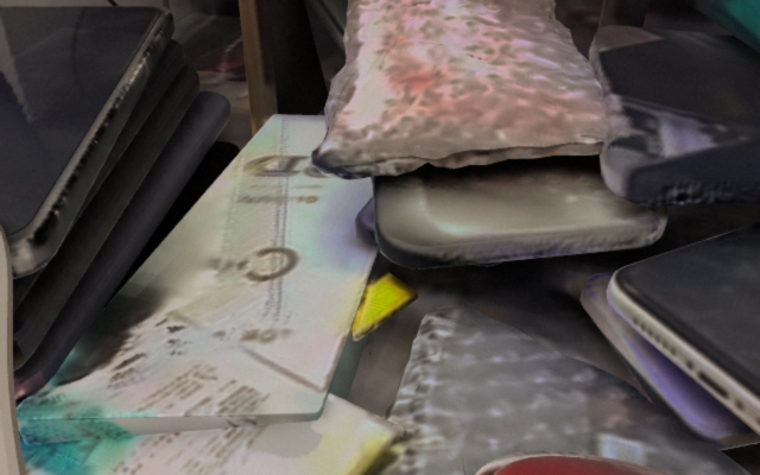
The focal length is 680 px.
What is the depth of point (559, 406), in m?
0.159
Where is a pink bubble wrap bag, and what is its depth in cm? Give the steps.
Position in the image: (424, 58)
Endpoints: (330, 90), (602, 90)
Span in the image = 602 - 330 = 272 px
Actual span ≈ 7.5 cm
Depth = focal length · actual span / span in the image = 680 · 7.5 / 272 = 18.8 cm
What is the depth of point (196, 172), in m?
0.244
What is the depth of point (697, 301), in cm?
16.4
